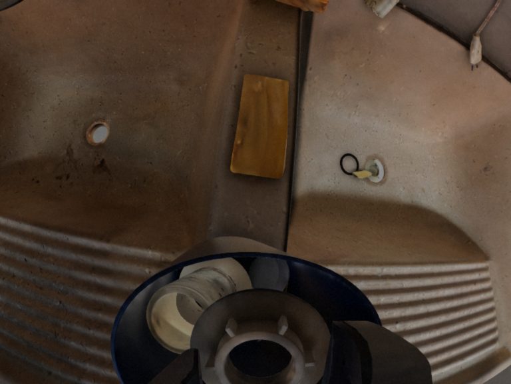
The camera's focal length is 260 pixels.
Distance from the fingertips to the yellow-brown rectangular block at [262, 100]: 8 inches.
